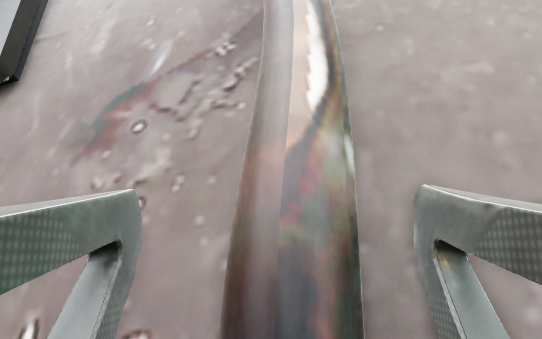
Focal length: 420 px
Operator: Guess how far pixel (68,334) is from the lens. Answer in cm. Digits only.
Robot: 7.7
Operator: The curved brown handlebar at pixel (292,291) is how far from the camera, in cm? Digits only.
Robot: 7.6
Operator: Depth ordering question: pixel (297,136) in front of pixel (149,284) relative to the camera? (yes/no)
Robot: yes
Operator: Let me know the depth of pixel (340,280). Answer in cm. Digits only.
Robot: 8.0
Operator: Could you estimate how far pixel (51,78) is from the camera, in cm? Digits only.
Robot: 21.2
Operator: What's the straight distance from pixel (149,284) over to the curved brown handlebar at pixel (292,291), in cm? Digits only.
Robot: 7.6
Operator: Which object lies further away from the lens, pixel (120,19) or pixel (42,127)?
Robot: pixel (120,19)
